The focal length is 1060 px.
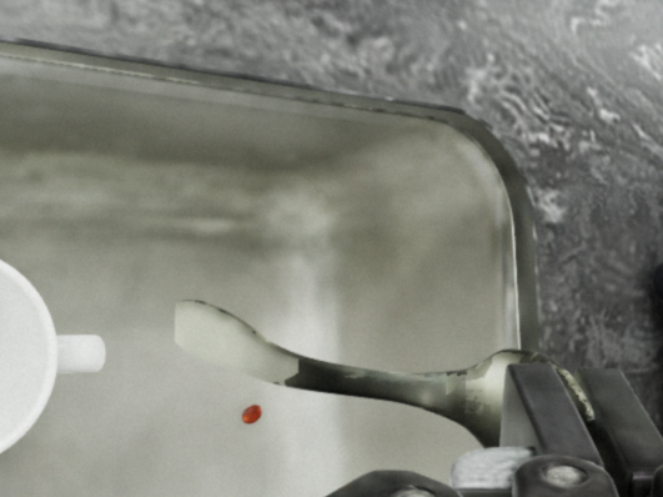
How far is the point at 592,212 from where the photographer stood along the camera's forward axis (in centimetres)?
43.3

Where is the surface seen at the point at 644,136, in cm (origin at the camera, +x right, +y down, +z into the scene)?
(13.7, -4.9, 45.9)

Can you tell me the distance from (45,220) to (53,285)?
0.089 ft

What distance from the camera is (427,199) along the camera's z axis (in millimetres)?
450

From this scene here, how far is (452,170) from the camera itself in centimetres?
43.1

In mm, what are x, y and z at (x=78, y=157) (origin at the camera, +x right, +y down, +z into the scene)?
(-102, -36, 430)

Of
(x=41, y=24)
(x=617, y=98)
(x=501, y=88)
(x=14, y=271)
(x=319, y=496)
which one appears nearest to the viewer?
(x=41, y=24)

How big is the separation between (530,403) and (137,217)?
0.339 m

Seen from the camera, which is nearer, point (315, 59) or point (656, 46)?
point (315, 59)

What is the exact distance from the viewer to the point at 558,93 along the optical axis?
1.403 ft

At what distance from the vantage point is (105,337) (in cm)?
45.5

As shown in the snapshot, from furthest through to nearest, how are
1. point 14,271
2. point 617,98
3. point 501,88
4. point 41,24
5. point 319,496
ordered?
point 319,496
point 617,98
point 501,88
point 14,271
point 41,24

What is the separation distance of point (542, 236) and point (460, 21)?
89mm

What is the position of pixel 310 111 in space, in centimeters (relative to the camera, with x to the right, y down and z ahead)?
(-0.8, -4.9, 37.7)

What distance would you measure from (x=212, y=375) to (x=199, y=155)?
0.106 meters

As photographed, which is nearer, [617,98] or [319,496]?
[617,98]

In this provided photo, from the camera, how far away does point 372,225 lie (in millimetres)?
482

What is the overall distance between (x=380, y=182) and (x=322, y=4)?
0.395ft

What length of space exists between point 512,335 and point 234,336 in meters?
0.186

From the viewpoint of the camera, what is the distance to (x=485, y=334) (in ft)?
1.404

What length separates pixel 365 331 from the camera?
0.487 meters

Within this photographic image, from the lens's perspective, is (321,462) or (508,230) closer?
(508,230)

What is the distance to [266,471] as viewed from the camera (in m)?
0.494
